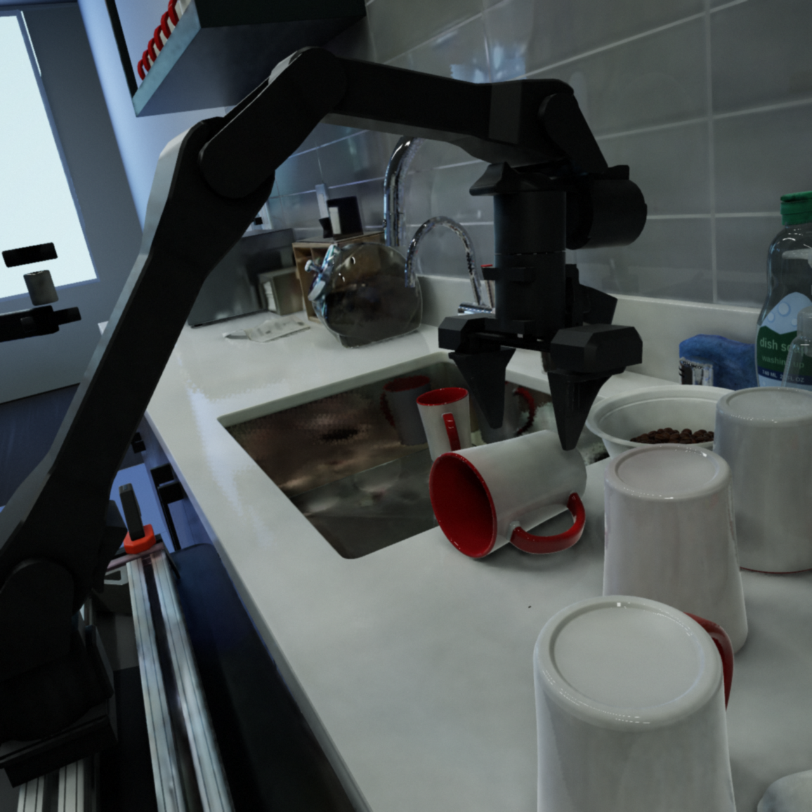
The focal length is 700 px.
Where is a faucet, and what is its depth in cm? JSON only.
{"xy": [394, 233], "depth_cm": 88.8}
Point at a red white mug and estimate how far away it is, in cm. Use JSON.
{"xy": [493, 490], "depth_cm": 53.5}
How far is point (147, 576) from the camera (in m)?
0.671
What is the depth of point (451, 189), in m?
1.259
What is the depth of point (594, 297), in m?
0.582
